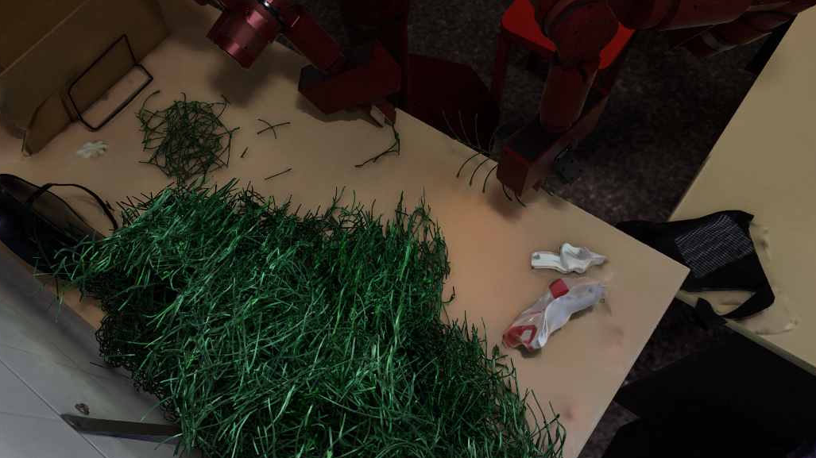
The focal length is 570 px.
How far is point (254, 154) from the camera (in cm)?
99.8
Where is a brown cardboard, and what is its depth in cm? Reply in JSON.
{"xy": [127, 11], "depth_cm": 98.1}
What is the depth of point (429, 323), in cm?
78.4
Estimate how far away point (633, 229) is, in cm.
90.3
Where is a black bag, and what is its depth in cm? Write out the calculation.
Position in the image: (719, 240)
Edge pixels: (683, 220), (712, 328)
Size in the image = √((712 − 683)² + (328 − 220)²) = 112 px
True size ≈ 17.6 cm
Depth = focal length × true size ÷ size in the image = 570 × 17.6 ÷ 112 = 89.6 cm
